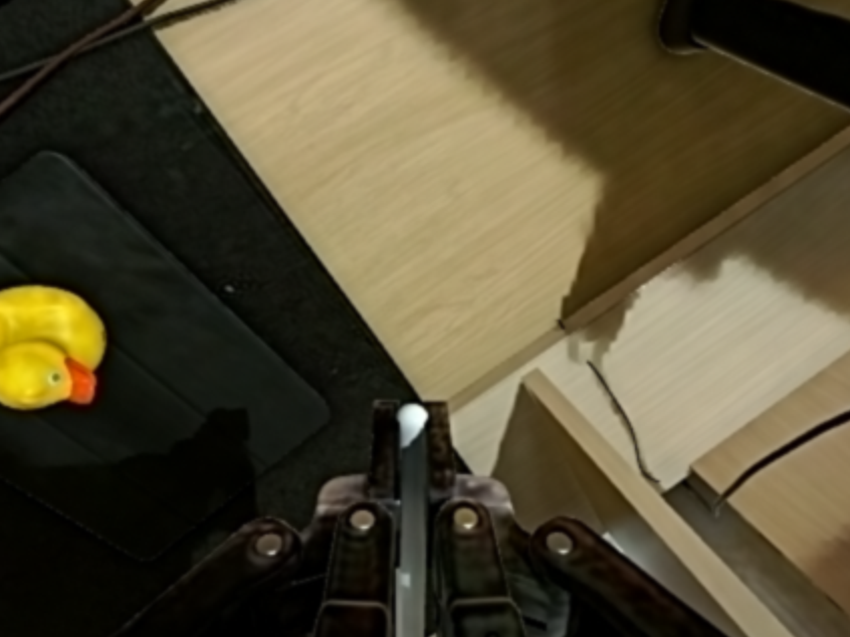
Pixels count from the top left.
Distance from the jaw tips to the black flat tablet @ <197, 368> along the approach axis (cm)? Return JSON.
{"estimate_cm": 18.3}
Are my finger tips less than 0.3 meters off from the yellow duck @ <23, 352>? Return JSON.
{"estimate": true}
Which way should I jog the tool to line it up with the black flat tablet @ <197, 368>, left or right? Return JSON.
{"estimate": "left"}
